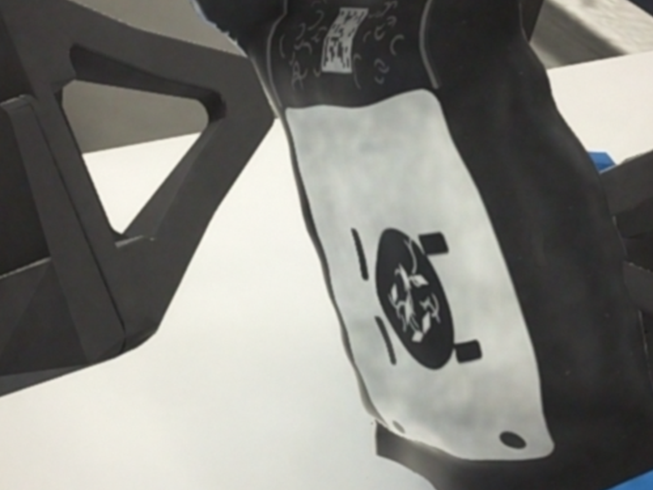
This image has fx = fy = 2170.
- Which one is farther, camera-wise: pixel x=589, y=367 or pixel x=54, y=305?
- Pixel x=589, y=367
- Which one is farther, camera-wise: pixel x=423, y=207 or pixel x=17, y=92?
- Pixel x=423, y=207
- How far away from the viewer does pixel x=495, y=181 sit?
- ~47 cm
- does pixel x=449, y=38 exceed 74 cm in distance from the camera
- Nope
- How far does the camera sit from pixel x=372, y=197?
- ~49 cm
- How far are pixel x=495, y=181 and pixel x=449, y=38 from each other?
- ~3 cm
- How far apart are pixel x=589, y=367 and pixel x=372, y=197 in real space, point to point?
- ~6 cm
